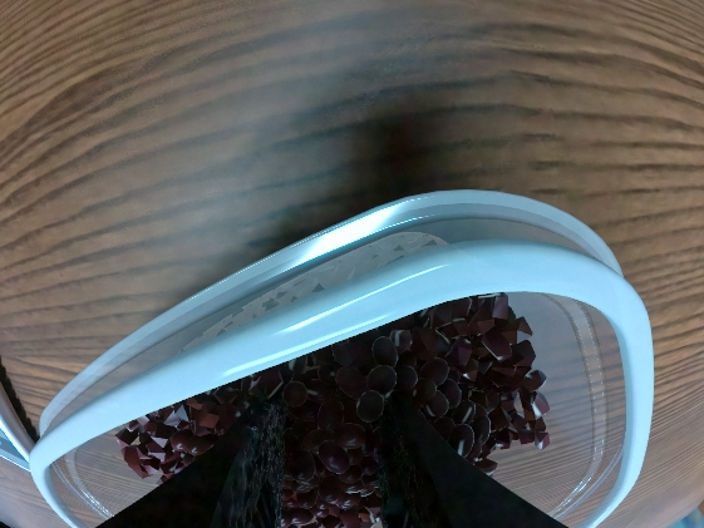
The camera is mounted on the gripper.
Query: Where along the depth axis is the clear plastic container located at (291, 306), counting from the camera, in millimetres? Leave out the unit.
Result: 39
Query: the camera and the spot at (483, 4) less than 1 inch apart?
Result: No
